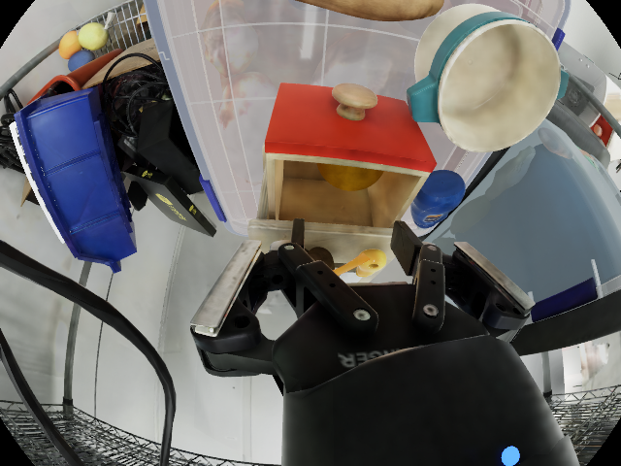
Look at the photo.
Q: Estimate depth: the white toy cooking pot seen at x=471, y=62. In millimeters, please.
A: It's roughly 152mm from the lens.
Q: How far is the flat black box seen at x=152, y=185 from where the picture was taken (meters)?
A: Maybe 0.403m.
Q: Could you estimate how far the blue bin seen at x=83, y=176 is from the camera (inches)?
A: Around 10.7in.
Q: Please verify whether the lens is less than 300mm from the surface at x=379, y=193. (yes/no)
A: Yes.
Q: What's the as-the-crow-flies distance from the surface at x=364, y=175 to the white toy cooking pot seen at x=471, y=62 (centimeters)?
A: Best guess: 15.1cm.
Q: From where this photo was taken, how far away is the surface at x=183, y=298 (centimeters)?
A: About 107.4cm from the camera.
